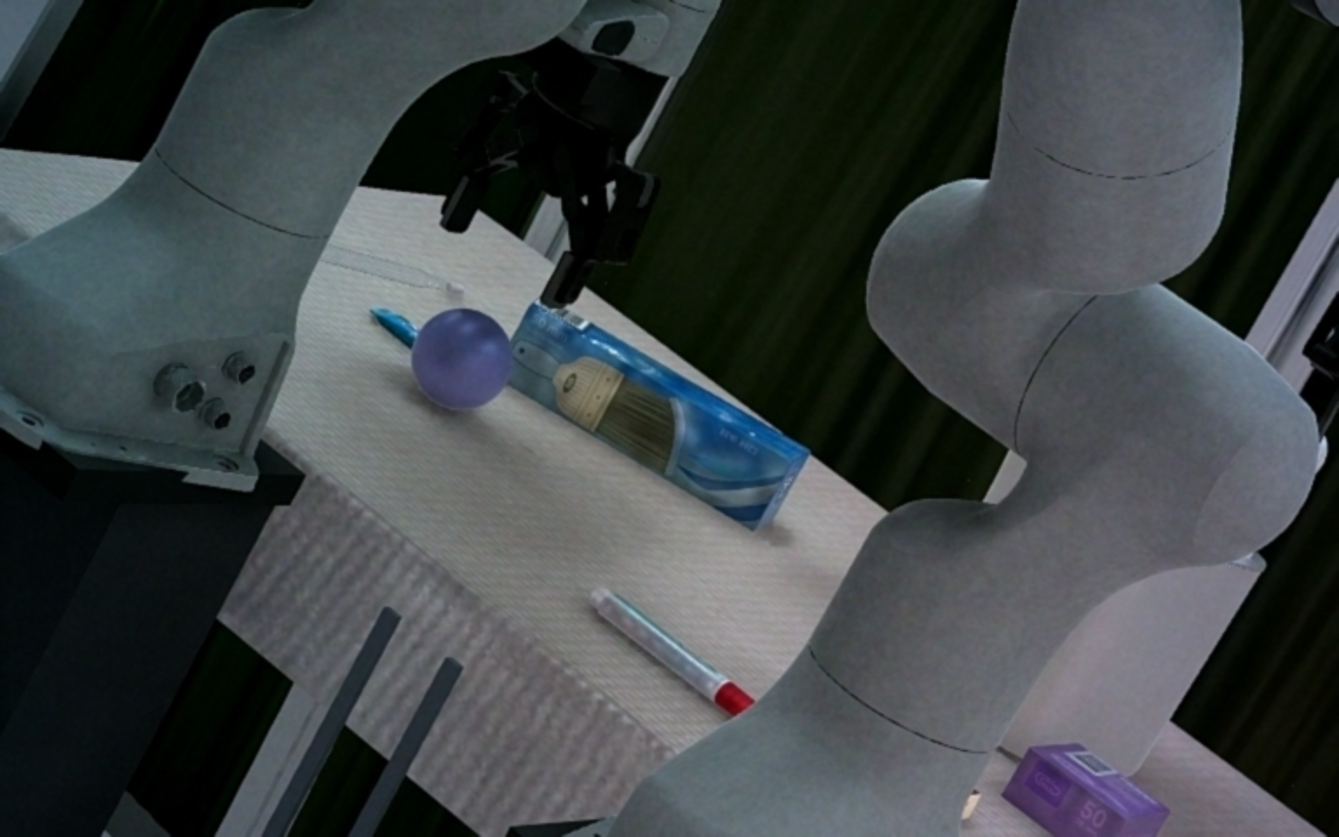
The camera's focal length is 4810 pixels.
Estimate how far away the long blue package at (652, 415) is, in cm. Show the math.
Physical span ≈ 20.6 cm
Endpoints: (514, 335), (787, 494)
Span in the image = √((787 − 514)² + (494 − 335)²) = 316 px
Depth = focal length × physical span / span in the image = 4810 × 20.6 / 316 = 313.6 cm
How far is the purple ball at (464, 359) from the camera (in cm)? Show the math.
Physical span ≈ 6.3 cm
Endpoints: (411, 359), (512, 359)
Span in the image = 512 − 411 = 101 px
Depth = focal length × physical span / span in the image = 4810 × 6.3 / 101 = 300.0 cm
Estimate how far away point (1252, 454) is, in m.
2.306
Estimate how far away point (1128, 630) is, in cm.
293.7
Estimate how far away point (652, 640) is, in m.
2.789
